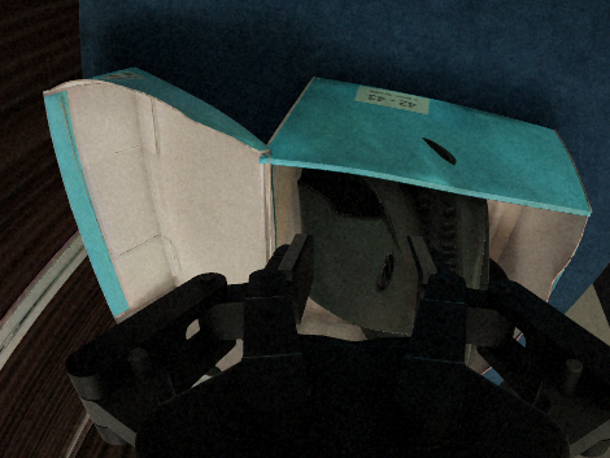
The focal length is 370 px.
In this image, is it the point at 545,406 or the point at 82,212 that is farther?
the point at 82,212

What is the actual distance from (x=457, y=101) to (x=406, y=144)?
0.261 ft

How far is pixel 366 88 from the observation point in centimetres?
25.1

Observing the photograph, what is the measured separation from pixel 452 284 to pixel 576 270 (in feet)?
1.03

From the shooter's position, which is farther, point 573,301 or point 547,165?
point 573,301

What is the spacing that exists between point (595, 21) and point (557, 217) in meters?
0.15

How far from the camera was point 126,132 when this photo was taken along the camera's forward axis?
326 millimetres

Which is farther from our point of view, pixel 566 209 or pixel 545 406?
pixel 566 209

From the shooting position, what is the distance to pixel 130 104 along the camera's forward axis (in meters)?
0.31

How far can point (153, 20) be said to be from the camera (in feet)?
0.87

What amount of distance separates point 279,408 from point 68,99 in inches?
12.62

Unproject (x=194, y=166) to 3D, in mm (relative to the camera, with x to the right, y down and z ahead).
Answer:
(-91, -48, 289)

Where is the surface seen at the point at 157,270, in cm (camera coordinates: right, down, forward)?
(-18.5, 5.5, 44.1)

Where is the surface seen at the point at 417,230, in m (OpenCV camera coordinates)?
(0.071, 0.001, 0.226)

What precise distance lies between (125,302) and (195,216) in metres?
0.19

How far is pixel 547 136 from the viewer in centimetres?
21.8

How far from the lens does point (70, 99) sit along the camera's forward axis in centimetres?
26.6

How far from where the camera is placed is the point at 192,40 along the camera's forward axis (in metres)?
0.27

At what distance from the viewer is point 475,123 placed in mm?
226

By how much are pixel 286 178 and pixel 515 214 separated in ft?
0.66

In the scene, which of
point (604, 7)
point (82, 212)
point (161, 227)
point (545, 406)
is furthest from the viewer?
point (161, 227)

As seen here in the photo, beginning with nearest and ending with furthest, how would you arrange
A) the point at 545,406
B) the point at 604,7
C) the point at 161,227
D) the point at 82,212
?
the point at 545,406 < the point at 604,7 < the point at 82,212 < the point at 161,227

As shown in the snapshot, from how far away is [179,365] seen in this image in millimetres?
96
